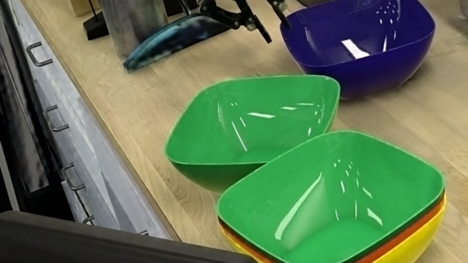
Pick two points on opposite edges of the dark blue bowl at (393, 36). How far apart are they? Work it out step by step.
Physical span ≈ 19.9 cm
Edges: (296, 63), (435, 23)
Span in pixels = √((435 - 296)² + (63 - 23)²) = 145 px
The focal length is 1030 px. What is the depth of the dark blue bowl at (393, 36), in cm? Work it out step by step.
Depth = focal length × physical span / span in pixels = 1030 × 19.9 / 145 = 141.4 cm
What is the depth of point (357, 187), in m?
1.134
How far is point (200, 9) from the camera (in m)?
1.335
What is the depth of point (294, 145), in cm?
131.4
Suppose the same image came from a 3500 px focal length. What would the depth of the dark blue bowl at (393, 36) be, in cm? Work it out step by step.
Depth = focal length × physical span / span in pixels = 3500 × 19.9 / 145 = 480.3 cm
